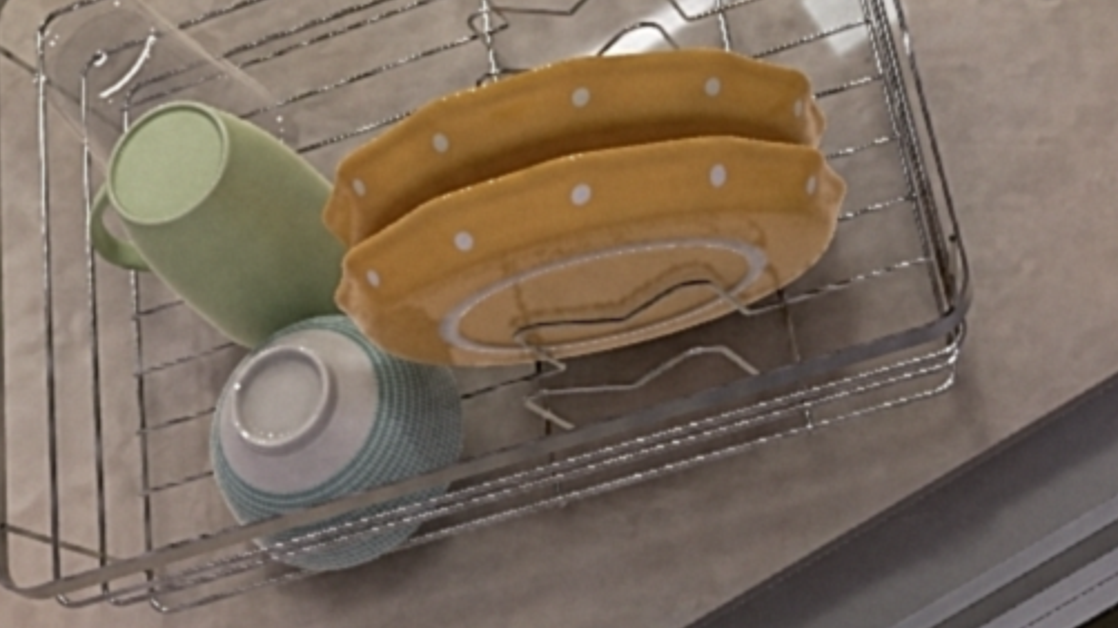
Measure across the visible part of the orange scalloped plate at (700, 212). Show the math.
Real size ≈ 18.8 cm
Edge pixels: (347, 315), (841, 179)
Apparent size = √((841 - 347)² + (315 - 179)²) = 512 px
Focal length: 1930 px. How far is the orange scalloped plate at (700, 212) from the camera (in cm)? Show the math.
Depth = focal length · real size / apparent size = 1930 · 18.8 / 512 = 70.9 cm
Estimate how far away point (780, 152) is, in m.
0.674
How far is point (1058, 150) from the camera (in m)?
0.807
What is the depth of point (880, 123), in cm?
83.8
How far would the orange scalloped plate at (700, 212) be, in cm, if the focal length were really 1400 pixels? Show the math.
Depth = focal length · real size / apparent size = 1400 · 18.8 / 512 = 51.4 cm
